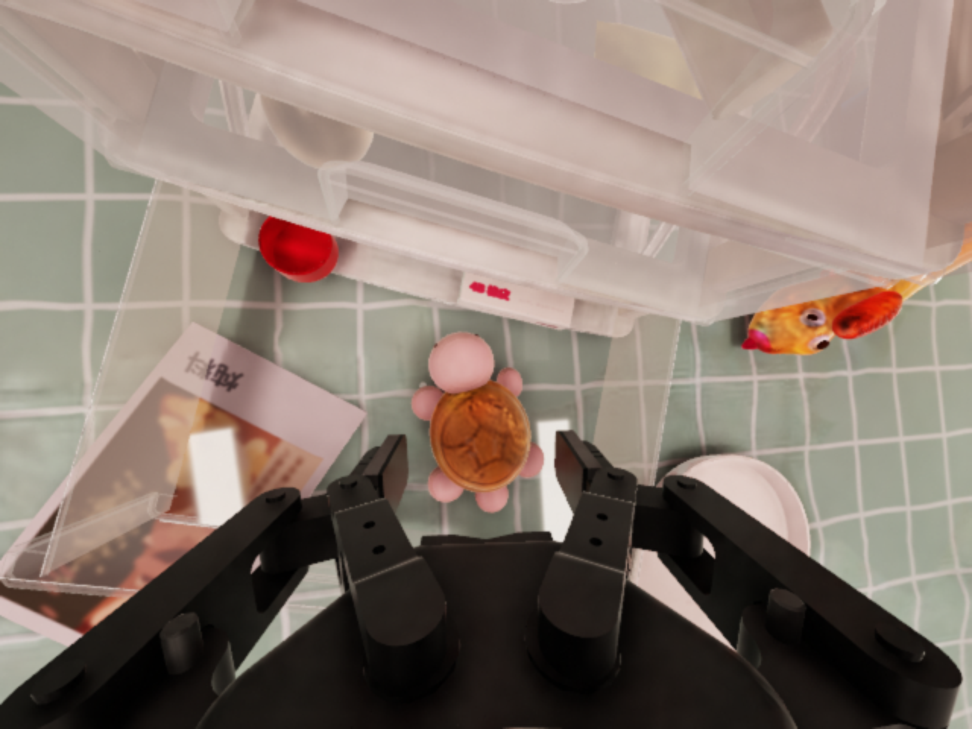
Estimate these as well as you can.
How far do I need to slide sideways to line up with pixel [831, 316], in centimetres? right by 18.8
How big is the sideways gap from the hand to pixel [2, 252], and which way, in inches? left by 8.2
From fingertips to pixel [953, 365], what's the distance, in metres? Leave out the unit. 0.353
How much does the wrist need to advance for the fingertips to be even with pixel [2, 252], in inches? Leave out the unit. 1.0
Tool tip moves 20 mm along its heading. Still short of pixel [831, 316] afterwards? Yes
